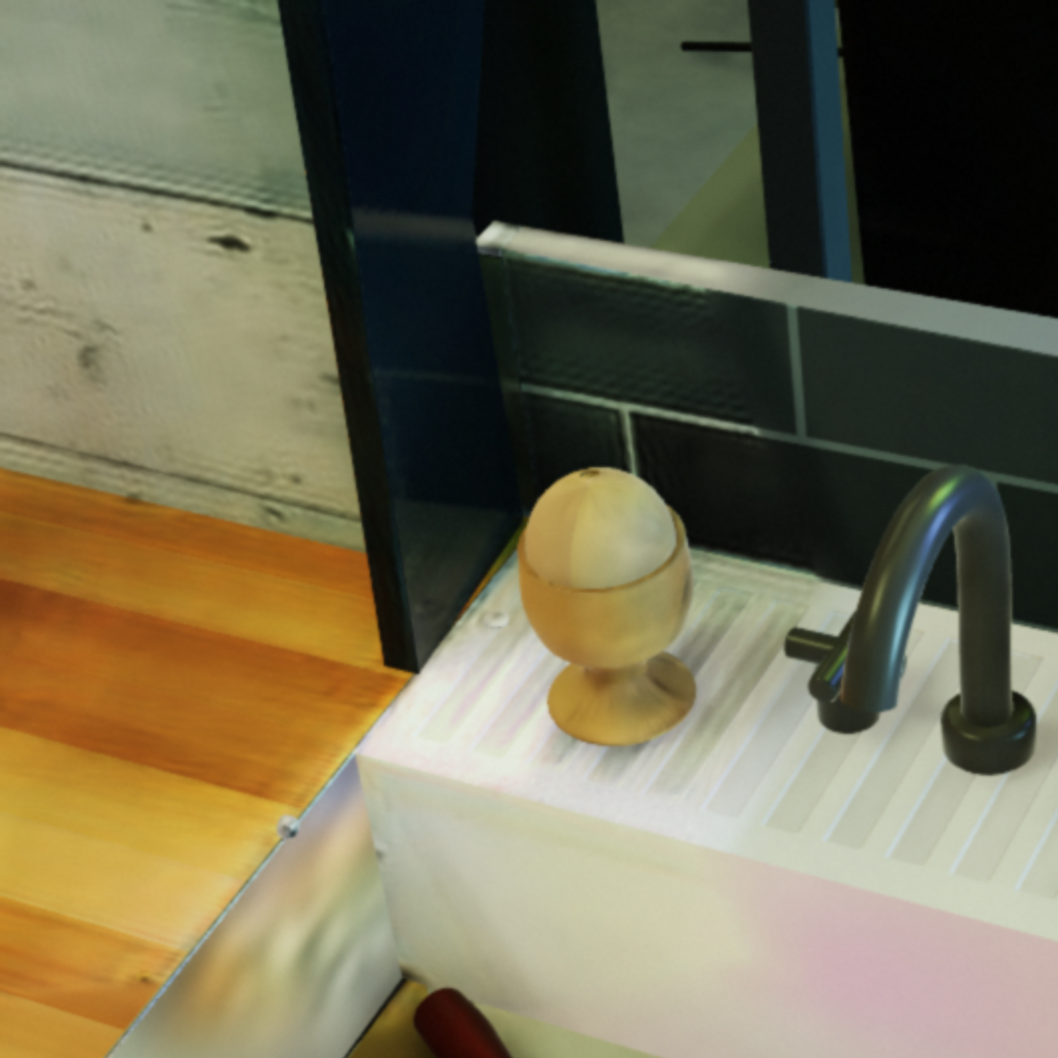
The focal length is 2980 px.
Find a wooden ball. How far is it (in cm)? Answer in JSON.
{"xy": [613, 531], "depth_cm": 79.6}
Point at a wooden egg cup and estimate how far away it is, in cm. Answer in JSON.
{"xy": [615, 687], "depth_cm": 83.7}
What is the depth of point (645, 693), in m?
0.84
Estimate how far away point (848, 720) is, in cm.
82.9
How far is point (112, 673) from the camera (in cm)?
88.7
